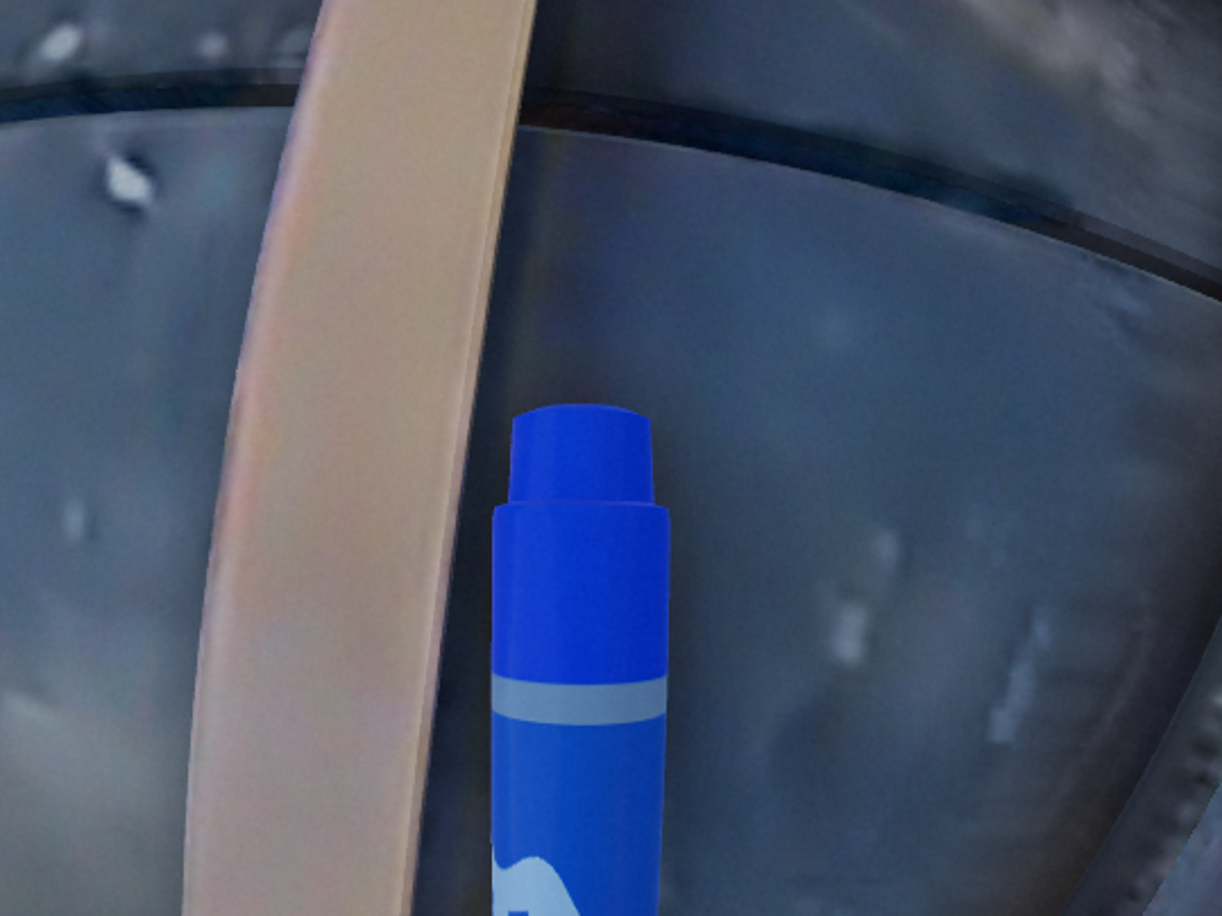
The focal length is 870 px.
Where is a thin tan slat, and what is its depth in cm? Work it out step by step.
Pixel: (309, 790)
Opposite edges: (206, 576), (448, 608)
Size in the image = √((448 - 206)² + (608 - 576)²) = 244 px
True size ≈ 2.8 cm
Depth = focal length · true size / size in the image = 870 · 2.8 / 244 = 10.0 cm
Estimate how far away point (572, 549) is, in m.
0.08
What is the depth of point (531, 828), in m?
0.09
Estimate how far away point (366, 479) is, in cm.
9.3
